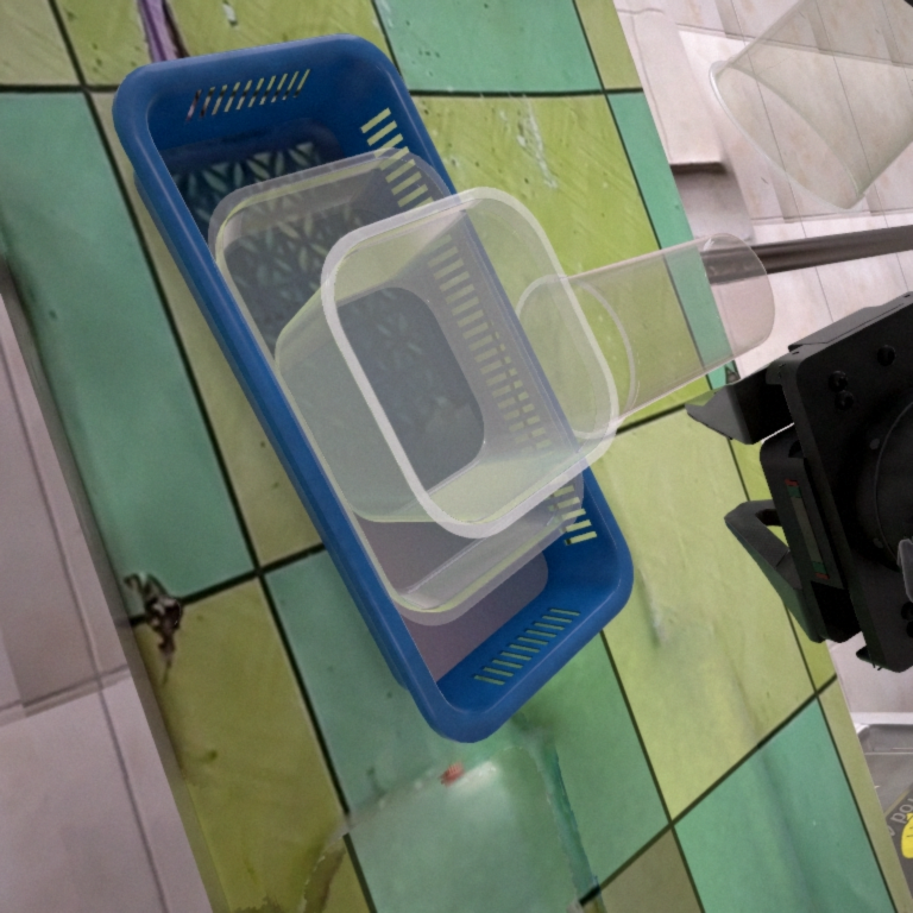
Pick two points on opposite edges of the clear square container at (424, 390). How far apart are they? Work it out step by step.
Actual size: about 13.8 cm
Opposite edges: (373, 222), (520, 516)
Size in pixels = sqrt((520 - 373)^2 + (516 - 222)^2) = 329 px
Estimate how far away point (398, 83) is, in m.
0.468
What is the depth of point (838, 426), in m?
0.262
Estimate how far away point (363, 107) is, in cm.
47.9
